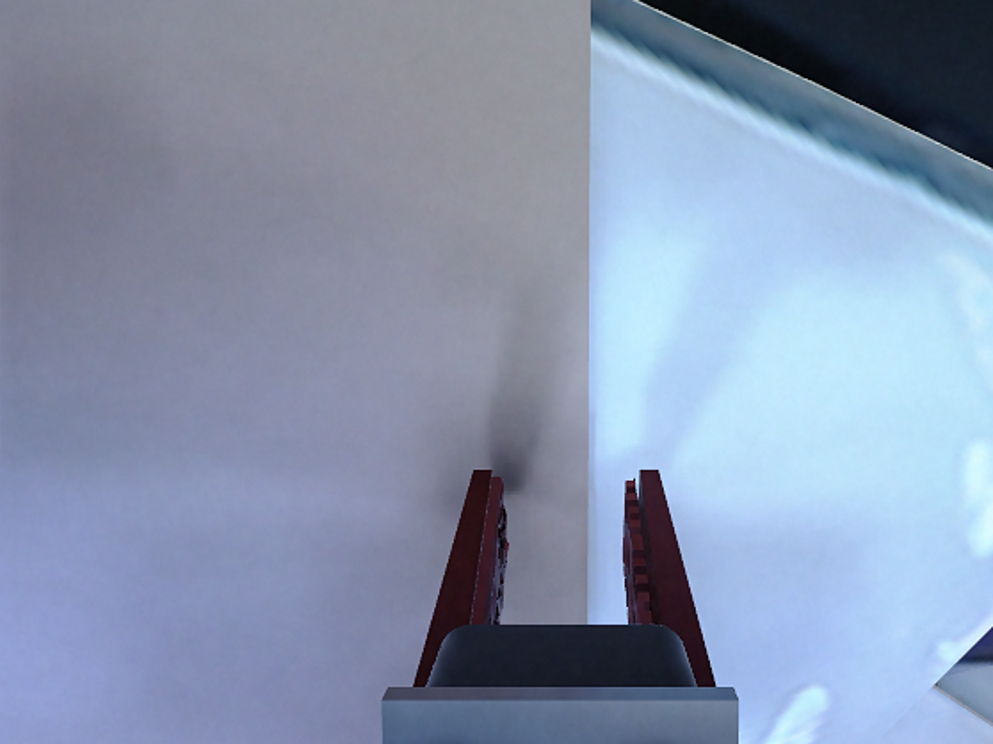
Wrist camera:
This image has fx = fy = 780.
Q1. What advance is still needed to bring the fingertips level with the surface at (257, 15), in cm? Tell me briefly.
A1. Looks like 1.1 cm.

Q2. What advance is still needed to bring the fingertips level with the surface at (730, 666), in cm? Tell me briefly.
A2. Looks like 1.4 cm.

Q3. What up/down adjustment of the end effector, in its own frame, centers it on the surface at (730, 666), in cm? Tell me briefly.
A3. Jog 6.2 cm down.

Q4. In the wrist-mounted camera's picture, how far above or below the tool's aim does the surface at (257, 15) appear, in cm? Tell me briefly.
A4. 9.5 cm up in the wrist view.

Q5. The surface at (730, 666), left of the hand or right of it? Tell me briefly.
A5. I'd say right.

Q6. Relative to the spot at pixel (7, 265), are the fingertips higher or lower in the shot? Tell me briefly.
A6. In the shot, the fingertips appear lower than the spot at pixel (7, 265).

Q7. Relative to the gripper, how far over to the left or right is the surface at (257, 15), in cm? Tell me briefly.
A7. Approximately 5.0 cm left.

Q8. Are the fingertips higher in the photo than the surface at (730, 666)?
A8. Yes.

